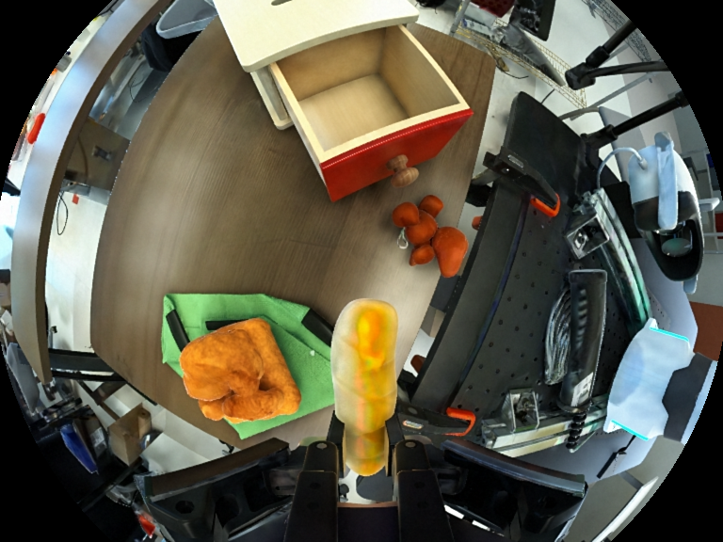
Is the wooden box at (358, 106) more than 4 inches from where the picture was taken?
Yes.
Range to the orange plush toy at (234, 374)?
Approximately 6.9 inches.
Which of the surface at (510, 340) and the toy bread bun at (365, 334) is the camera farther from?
My answer is the surface at (510, 340).
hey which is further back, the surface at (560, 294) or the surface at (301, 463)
The surface at (560, 294) is farther.
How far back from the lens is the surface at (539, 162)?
9.4 inches or so.
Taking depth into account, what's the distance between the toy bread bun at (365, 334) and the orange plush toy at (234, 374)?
The distance is about 5.2 inches.
